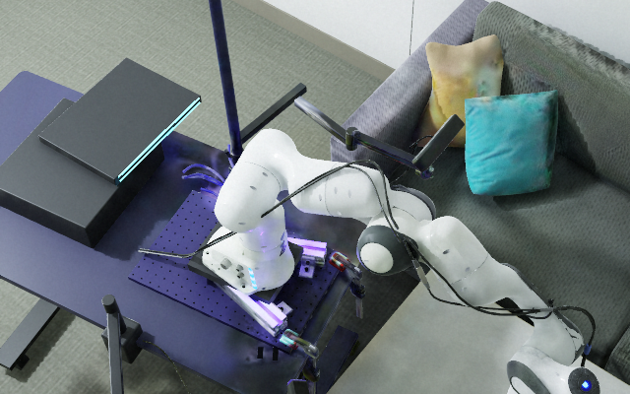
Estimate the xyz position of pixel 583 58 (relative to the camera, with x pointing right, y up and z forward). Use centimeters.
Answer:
(78.6, 40.5, 270.4)

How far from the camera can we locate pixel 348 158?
271.7 centimetres

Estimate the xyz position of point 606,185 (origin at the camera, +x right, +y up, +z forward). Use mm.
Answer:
(895, 35, 2832)

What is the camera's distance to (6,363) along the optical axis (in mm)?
2921

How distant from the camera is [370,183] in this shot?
1.79 metres

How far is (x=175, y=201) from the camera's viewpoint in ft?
8.01

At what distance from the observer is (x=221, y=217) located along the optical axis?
1886 millimetres

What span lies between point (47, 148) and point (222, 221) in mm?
770

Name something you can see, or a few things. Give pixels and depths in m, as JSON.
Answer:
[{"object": "computer", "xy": [93, 126], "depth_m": 2.441}, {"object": "teal pillow", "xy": [517, 139], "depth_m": 2.712}]

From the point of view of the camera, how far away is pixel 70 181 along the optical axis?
2366mm

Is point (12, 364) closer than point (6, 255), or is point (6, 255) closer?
point (6, 255)

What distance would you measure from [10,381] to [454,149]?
5.252 ft

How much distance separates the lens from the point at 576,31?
2905 mm

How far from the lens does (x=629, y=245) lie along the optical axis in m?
2.73

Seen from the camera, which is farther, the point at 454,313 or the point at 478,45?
the point at 478,45

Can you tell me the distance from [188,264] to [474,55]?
3.746 feet

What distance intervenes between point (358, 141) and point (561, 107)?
0.77 meters

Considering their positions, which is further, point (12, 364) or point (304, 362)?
point (12, 364)
